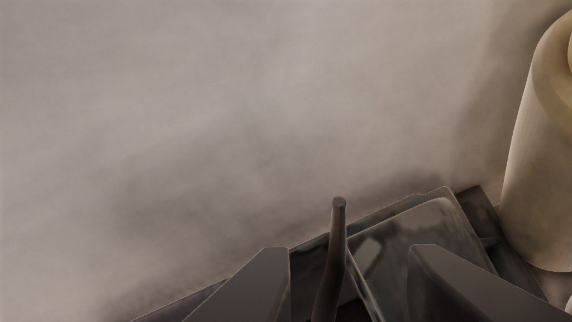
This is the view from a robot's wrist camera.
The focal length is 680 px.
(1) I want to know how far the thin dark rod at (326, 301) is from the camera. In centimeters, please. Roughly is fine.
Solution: Close to 15 centimeters.
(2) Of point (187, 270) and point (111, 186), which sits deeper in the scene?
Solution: That's point (187, 270).
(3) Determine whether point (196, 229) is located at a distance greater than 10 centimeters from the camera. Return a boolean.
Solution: True
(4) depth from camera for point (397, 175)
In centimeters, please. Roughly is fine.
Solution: 24 centimeters from the camera.
